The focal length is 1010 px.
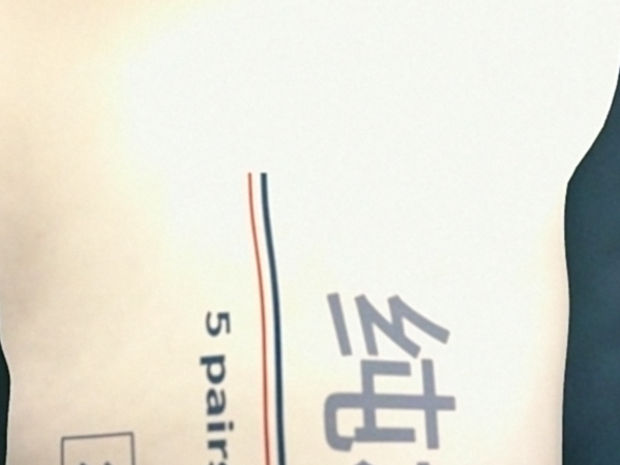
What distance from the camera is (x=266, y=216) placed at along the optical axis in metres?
0.152

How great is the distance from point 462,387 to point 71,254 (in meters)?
0.063

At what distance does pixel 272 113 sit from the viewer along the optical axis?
0.507 ft

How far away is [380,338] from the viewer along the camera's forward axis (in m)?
0.151

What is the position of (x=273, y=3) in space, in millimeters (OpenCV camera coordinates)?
(-6, -36, 160)

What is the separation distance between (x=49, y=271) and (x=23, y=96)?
1.13 inches

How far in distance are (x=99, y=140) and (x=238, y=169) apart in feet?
0.076

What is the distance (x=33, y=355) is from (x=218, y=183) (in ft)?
0.134

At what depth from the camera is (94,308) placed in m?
0.155

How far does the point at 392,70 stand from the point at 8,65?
0.063m

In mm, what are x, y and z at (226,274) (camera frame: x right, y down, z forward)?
(-13, 6, 151)

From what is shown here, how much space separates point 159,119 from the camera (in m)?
0.154

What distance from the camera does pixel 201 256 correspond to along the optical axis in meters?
0.151

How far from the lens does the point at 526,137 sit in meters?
0.157

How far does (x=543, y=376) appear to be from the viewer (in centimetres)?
15.3

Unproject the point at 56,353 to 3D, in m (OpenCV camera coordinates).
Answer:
(-0.039, 0.019, 0.157)

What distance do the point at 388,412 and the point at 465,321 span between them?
18 millimetres

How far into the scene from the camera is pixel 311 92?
0.156 m
